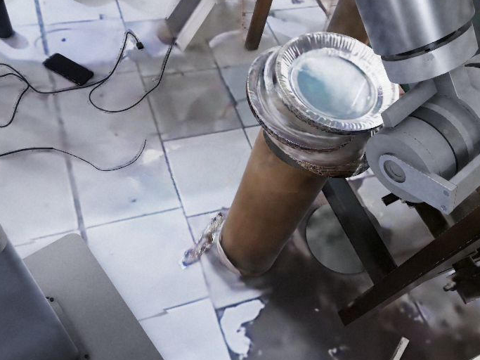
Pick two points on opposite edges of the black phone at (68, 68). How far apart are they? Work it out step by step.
True size ≈ 17.0 cm
Edges: (49, 58), (88, 80)
Size in the image = √((88 - 49)² + (80 - 58)²) = 45 px
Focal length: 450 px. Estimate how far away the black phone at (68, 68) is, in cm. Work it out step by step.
Depth = focal length · true size / size in the image = 450 · 17.0 / 45 = 170.0 cm
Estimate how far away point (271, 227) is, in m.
1.11
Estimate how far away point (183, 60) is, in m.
1.77
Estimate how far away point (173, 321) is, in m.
1.25
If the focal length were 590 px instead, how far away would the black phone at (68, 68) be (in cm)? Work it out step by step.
Depth = focal length · true size / size in the image = 590 · 17.0 / 45 = 222.9 cm
